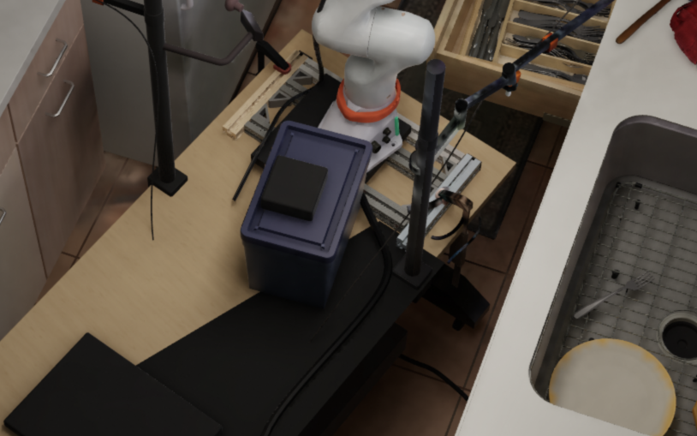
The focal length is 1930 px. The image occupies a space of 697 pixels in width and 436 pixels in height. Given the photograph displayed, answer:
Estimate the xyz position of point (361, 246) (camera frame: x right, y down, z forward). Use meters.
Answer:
(0.029, 0.061, 4.155)

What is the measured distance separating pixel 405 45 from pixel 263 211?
1.457 feet

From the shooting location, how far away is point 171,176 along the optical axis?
164.82 inches

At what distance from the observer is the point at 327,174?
3.94m

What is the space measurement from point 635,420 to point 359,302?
2.054 ft

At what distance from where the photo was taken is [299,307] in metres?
4.07

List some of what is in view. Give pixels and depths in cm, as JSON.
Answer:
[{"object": "laptop computer", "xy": [134, 433], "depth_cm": 387.1}, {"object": "black square box", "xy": [286, 179], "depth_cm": 391.1}, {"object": "dark blue container", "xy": [294, 142], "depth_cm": 400.8}]

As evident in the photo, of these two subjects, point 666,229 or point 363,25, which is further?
point 666,229

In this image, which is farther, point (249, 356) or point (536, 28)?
point (536, 28)

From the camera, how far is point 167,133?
404.5cm

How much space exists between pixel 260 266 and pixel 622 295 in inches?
30.85

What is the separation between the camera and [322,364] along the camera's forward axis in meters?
3.98

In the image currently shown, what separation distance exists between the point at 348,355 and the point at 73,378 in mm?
567

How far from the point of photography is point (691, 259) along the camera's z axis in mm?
4213

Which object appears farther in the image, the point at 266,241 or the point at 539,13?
the point at 539,13

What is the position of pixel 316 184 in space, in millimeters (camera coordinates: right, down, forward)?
(-65, -68, 3907)

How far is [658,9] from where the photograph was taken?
13.950ft

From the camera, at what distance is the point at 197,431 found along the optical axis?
3.88m
